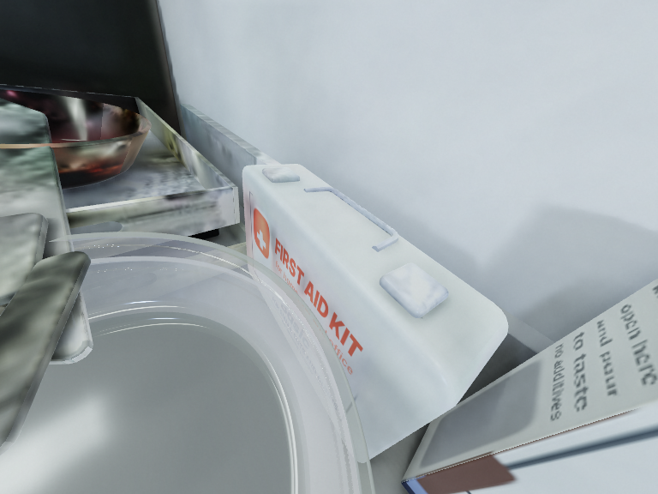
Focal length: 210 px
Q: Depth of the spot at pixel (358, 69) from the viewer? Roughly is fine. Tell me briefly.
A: Looks like 0.16 m.
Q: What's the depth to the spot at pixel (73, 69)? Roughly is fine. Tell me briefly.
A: Somewhere near 0.38 m.
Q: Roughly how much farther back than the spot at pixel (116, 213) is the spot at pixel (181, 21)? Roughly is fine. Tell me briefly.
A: Roughly 0.20 m.
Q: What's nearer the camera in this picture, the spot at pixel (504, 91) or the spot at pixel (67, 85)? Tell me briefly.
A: Closer: the spot at pixel (504, 91)
